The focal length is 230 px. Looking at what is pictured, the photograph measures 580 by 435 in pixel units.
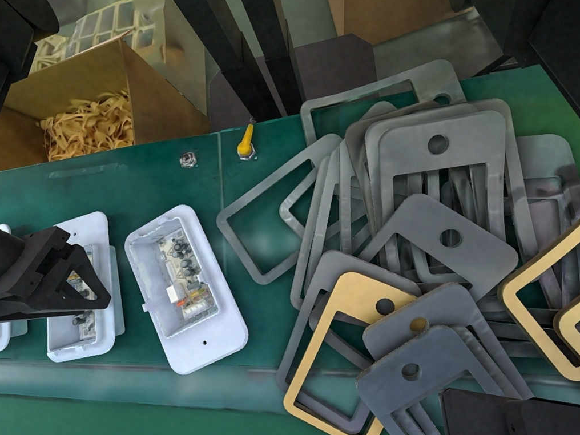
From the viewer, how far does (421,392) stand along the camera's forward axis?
0.195 m

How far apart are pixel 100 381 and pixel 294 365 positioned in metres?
0.267

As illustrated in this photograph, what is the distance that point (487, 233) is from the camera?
0.188 metres

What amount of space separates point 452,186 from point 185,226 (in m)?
0.286

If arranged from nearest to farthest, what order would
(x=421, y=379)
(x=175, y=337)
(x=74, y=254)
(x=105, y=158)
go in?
1. (x=421, y=379)
2. (x=74, y=254)
3. (x=175, y=337)
4. (x=105, y=158)

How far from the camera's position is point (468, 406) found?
4.16 inches

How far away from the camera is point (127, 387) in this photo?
0.298m

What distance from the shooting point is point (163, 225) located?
267mm

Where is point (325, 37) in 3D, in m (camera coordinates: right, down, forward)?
(0.164, -0.840, 1.084)

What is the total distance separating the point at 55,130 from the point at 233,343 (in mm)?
1117

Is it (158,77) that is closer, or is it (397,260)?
(397,260)

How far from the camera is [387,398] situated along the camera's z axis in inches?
7.79

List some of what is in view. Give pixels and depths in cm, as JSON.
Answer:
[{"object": "piled gasket", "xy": [345, 240], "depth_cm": 24.3}, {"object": "grey gasket", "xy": [463, 131], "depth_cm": 19.2}, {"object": "white housing", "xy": [182, 282], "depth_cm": 28.4}]

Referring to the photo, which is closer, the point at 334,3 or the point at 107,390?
the point at 107,390

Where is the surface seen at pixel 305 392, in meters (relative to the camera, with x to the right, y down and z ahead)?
(0.016, 0.187, 0.249)

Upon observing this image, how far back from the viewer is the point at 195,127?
950mm

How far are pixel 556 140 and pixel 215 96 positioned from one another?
93.8 centimetres

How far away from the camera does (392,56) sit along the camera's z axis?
100.9 centimetres
